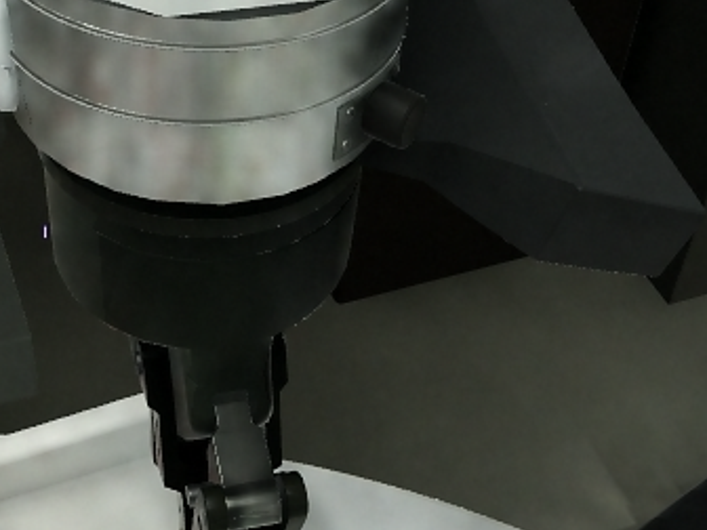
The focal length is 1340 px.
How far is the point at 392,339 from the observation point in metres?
1.602

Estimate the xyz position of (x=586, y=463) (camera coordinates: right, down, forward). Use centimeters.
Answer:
(25.8, 22.2, 149.4)

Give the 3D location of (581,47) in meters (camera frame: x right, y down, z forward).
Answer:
(0.056, -0.054, 0.335)

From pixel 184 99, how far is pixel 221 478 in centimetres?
10.4

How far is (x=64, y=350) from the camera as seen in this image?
154.8cm

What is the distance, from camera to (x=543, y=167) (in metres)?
0.289

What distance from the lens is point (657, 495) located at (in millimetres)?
1471

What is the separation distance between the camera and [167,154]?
0.266 meters

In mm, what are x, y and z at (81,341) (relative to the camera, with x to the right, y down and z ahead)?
(-321, 90, 1559)

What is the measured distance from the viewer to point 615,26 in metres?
1.491

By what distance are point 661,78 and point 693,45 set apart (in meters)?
0.077

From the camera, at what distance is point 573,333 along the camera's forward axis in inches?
64.34

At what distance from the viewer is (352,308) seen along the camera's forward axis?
1634mm

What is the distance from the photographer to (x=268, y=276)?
0.995ft
